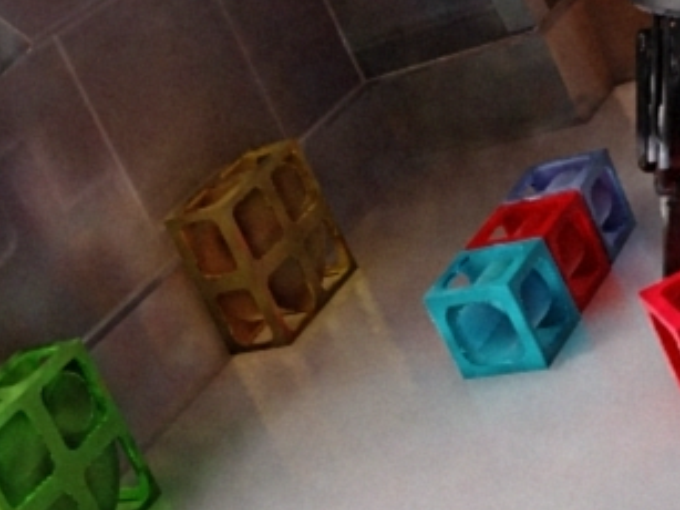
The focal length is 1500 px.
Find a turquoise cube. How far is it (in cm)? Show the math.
Location: (472, 318)
Endpoints: (443, 341), (562, 281)
Apparent span = sqrt((562 - 443)**2 + (341 - 281)**2) = 133 px
Physical span ~ 6.2 cm
Distance from the camera = focal length * physical span / apparent span = 1500 * 6.2 / 133 = 69.9 cm
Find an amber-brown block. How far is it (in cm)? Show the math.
Location: (246, 233)
Endpoints: (223, 168), (304, 330)
Apparent span = sqrt((304 - 223)**2 + (330 - 168)**2) = 181 px
Physical span ~ 11.0 cm
Distance from the camera = focal length * physical span / apparent span = 1500 * 11.0 / 181 = 91.2 cm
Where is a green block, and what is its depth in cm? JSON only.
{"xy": [1, 475], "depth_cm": 67.3}
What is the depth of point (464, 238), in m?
0.87
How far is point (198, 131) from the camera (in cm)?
92.1
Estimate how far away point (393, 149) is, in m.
1.05
